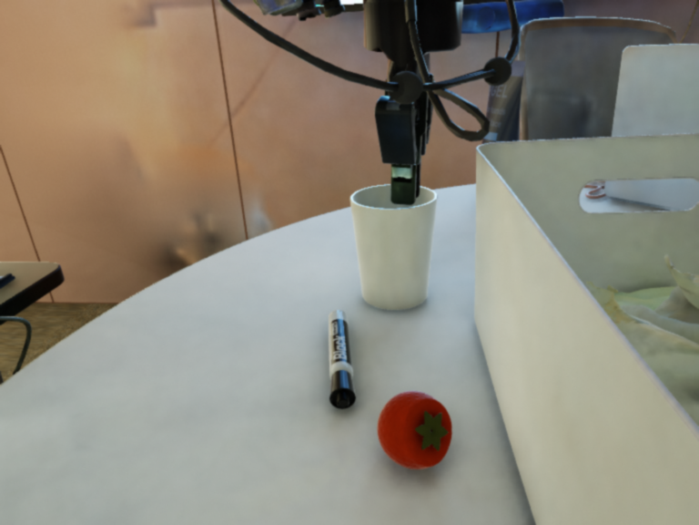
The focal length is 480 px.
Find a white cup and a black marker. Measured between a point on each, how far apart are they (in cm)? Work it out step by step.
White cup: at (403, 254), depth: about 44.5 cm
Black marker: at (341, 363), depth: about 37.1 cm
Gap in the image plane: about 10.1 cm
Depth gap = 44.5 - 37.1 = 7.4 cm
Straight-line distance = sqrt(gap in the image plane^2 + depth gap^2) = sqrt(10.1^2 + 7.4^2) = 12.5 cm
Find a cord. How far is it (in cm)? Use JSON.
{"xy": [27, 323], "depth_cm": 48.3}
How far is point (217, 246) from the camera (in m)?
1.907
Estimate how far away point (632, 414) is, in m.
0.139
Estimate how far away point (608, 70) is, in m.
1.171
